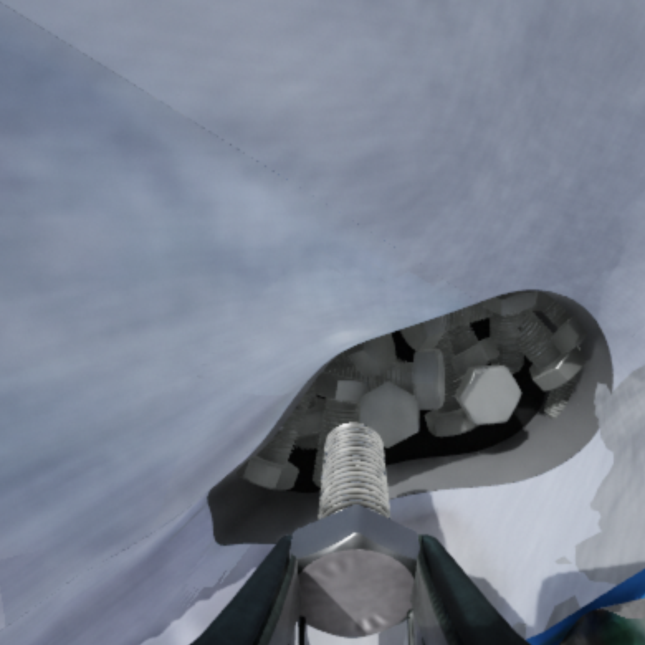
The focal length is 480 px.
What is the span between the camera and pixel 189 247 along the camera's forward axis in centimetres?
9.7

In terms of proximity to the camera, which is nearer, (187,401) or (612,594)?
(187,401)

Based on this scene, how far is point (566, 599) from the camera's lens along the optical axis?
0.370 feet

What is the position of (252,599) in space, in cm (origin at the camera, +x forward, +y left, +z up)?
(6.6, 1.0, -4.0)

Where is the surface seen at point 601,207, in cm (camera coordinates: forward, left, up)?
(13.4, -7.8, 3.2)

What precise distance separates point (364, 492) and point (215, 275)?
5.4 cm

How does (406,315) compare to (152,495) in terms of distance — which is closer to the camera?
(152,495)

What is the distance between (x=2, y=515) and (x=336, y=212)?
0.305 ft

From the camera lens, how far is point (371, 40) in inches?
3.88

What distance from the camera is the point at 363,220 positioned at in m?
0.116

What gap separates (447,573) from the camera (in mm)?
73

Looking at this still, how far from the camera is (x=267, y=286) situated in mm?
115

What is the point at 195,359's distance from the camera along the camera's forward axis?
0.118 m

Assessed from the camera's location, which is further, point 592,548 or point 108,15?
point 592,548

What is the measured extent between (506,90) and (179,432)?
11.4cm

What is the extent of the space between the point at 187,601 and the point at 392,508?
2.89 inches

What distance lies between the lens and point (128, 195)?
8.5 cm
